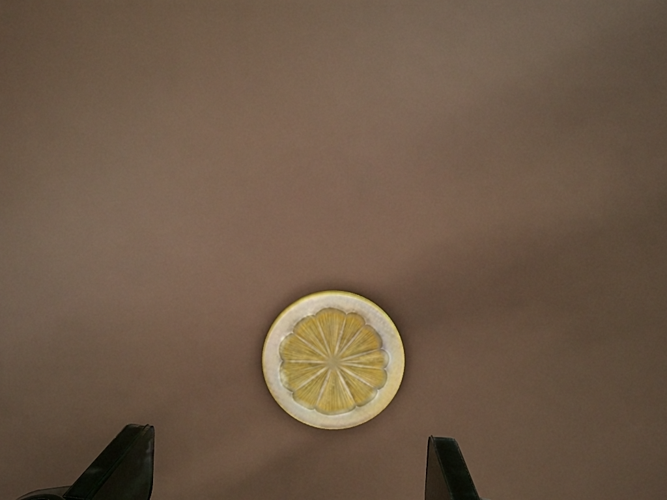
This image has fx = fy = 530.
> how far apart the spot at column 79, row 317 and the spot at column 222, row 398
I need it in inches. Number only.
2.8
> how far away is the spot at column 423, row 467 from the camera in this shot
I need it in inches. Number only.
9.3
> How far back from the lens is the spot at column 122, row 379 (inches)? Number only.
9.1
